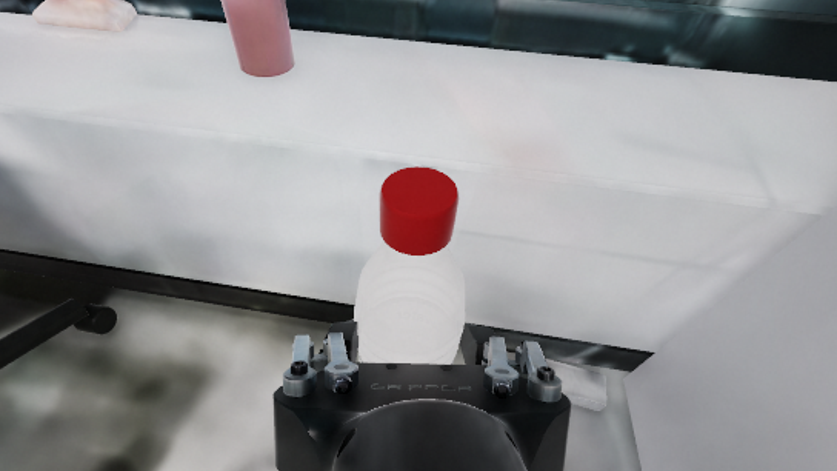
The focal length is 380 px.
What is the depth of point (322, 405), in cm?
11.1
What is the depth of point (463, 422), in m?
0.084
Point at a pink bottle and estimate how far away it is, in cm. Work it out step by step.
Position in the image: (256, 31)
Opposite edges: (224, 13), (284, 1)
Size in the image = √((284 - 224)² + (13 - 1)²) = 61 px
True size ≈ 7.1 cm
Depth = focal length × true size / size in the image = 380 × 7.1 / 61 = 44.2 cm
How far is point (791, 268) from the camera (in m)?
0.369
